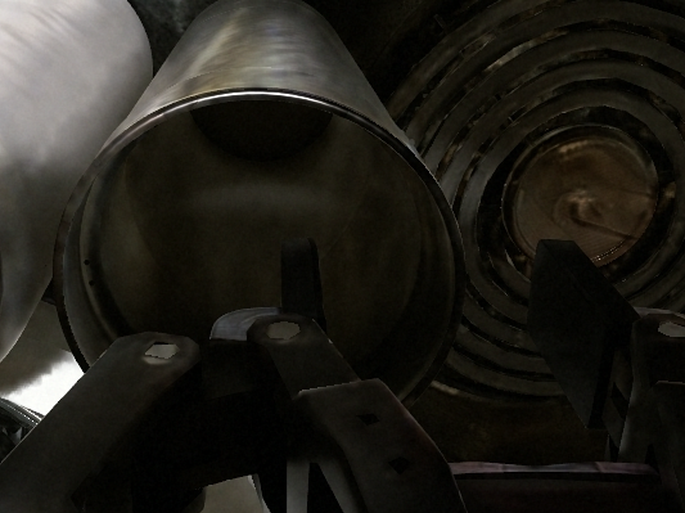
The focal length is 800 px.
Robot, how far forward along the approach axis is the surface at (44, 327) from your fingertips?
Around 0.122 metres to go.
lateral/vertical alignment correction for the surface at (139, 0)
Go 0.082 metres left and 0.038 metres up.
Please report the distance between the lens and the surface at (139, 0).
That's 0.313 metres.
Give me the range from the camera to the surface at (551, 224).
0.346 metres or so.
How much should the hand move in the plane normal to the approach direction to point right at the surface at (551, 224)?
It's 0.090 metres right and 0.054 metres down.
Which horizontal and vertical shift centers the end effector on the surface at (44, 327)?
Shift it 0.120 metres left and 0.076 metres down.
